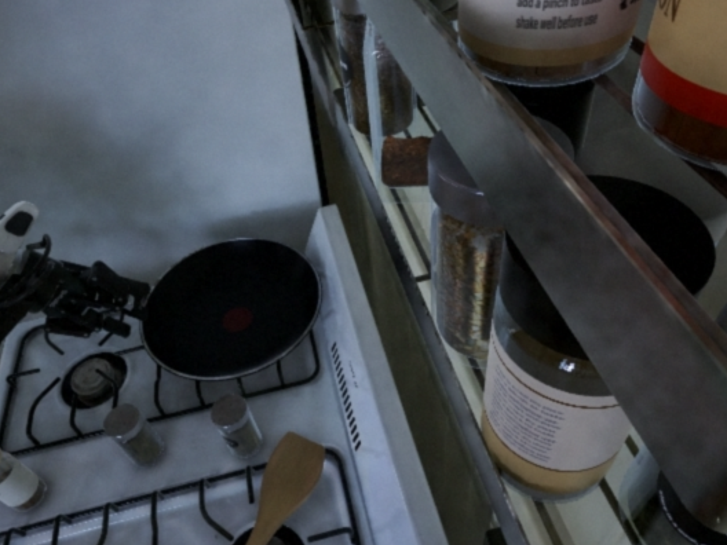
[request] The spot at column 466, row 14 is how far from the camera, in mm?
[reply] About 131 mm
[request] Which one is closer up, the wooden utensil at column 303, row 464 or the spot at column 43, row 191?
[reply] The wooden utensil at column 303, row 464
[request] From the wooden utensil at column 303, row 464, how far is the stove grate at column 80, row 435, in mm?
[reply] About 331 mm
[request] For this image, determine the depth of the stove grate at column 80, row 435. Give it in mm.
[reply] About 761 mm
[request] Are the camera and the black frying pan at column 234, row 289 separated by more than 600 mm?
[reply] Yep
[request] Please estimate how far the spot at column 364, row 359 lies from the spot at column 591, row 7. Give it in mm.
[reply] About 599 mm
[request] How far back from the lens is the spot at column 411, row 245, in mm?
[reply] About 566 mm
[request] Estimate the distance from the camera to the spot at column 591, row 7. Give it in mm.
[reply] About 116 mm
